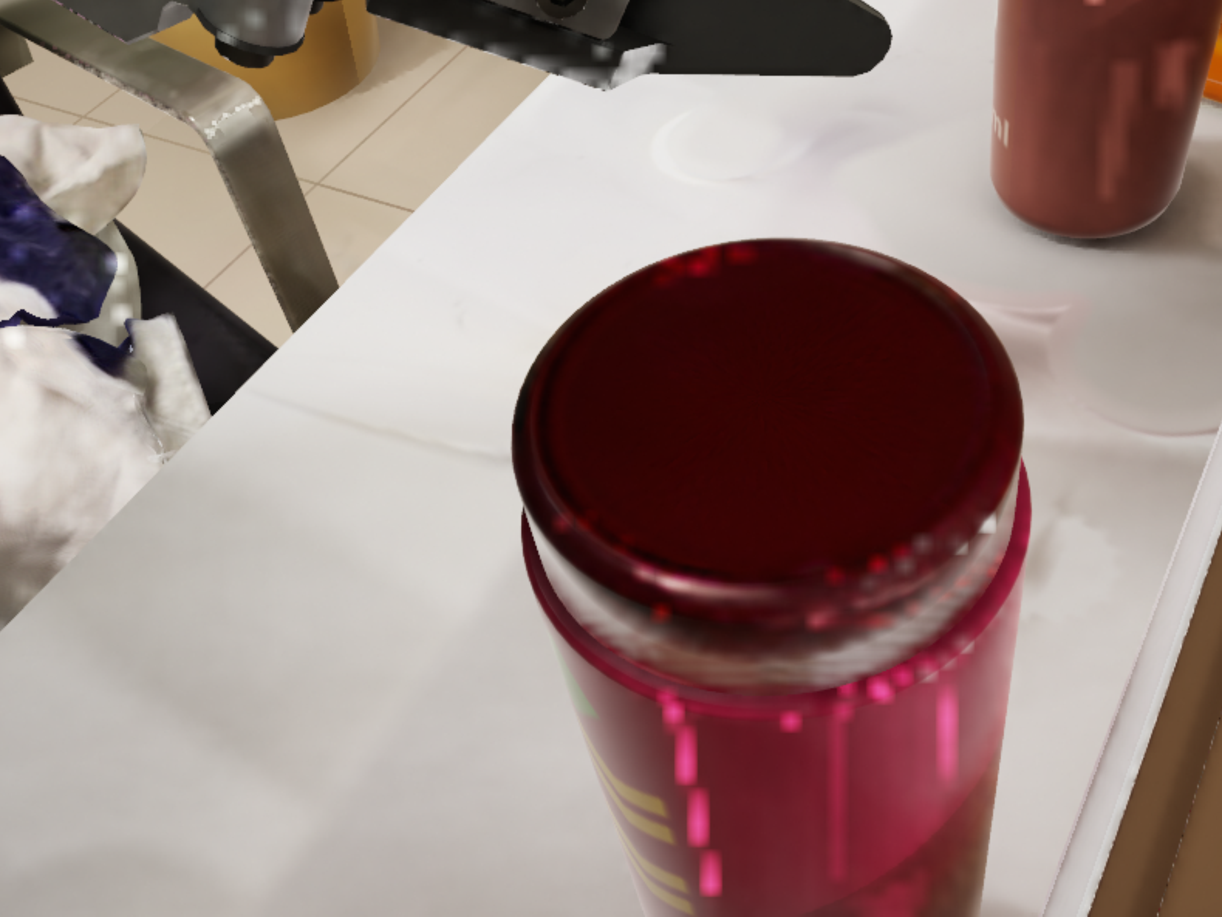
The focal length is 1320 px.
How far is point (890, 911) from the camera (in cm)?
18.5
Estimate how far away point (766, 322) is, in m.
0.157
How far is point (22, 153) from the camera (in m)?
1.025
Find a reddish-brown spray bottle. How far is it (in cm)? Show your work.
Position in the image: (1075, 85)
Edge pixels: (993, 76), (1204, 84)
Span in pixels = √((1204 − 993)² + (84 − 76)²) = 211 px
Physical span ≈ 6.3 cm
Depth = focal length × physical span ÷ span in pixels = 1320 × 6.3 ÷ 211 = 39.4 cm
